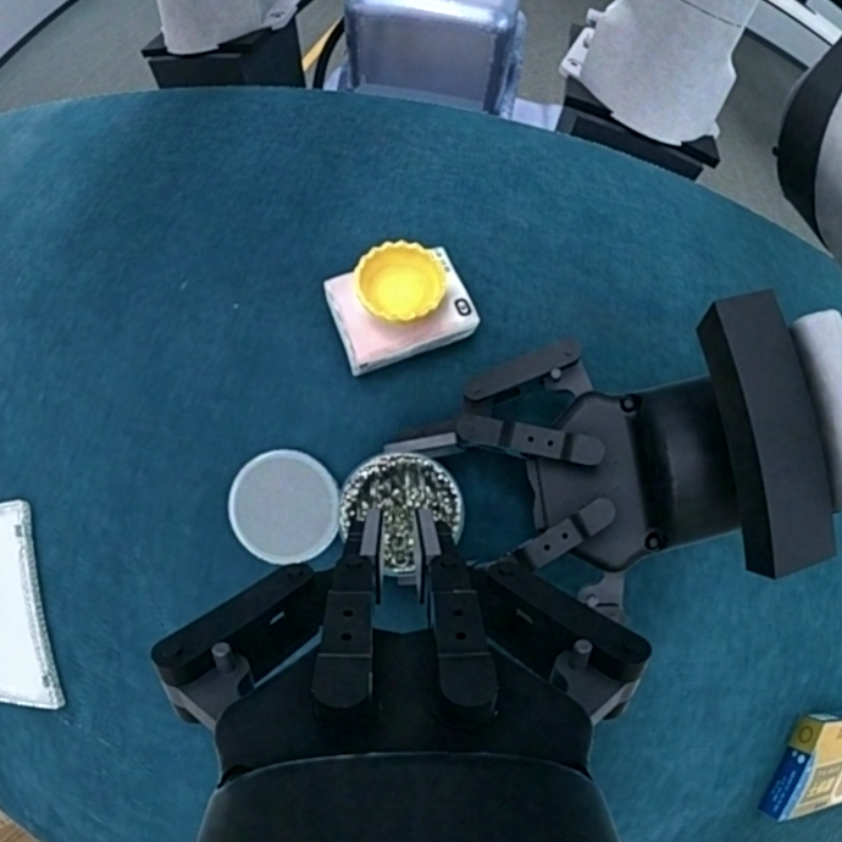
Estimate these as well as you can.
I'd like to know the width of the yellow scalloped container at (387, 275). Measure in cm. 4.8 cm
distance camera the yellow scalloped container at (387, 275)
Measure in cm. 24.1 cm
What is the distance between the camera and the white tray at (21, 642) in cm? 18.7 cm
